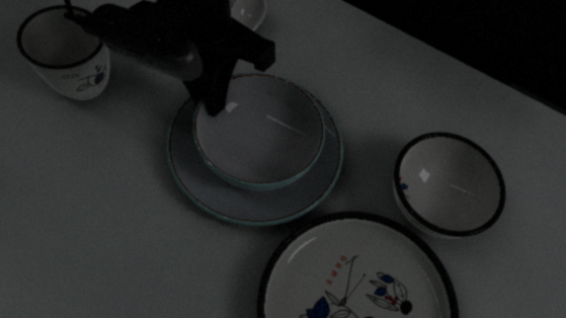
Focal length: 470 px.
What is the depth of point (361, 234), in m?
0.471
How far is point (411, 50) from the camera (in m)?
0.597
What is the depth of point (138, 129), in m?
0.496
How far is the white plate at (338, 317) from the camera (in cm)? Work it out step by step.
Physical size ≈ 18.6 cm
Opposite edges: (257, 315), (458, 315)
Size in the image = 458 − 257 = 201 px
Distance = focal length × physical size ÷ size in the image = 470 × 18.6 ÷ 201 = 43.5 cm
